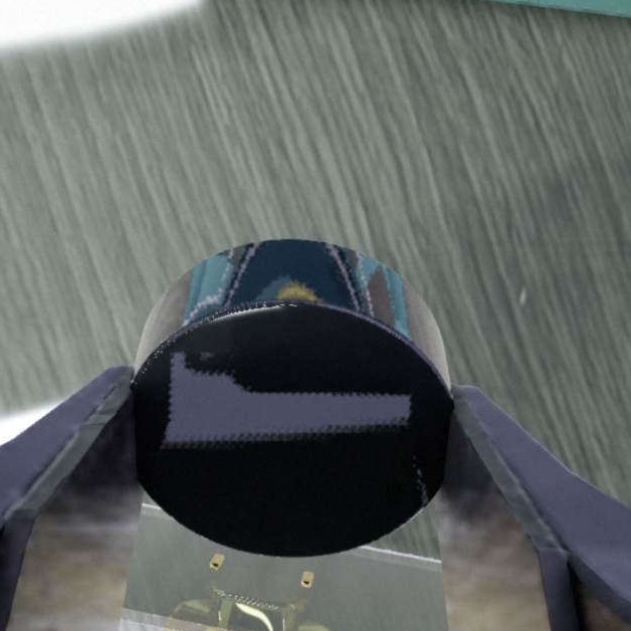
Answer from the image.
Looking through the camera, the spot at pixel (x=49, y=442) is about eleven centimetres away.
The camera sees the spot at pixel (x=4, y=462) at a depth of ten centimetres.
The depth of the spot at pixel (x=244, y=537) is fifteen centimetres.
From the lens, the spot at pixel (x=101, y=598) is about twelve centimetres away.
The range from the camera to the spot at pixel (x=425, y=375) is thirteen centimetres.
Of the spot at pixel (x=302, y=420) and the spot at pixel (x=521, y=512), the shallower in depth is the spot at pixel (x=521, y=512).
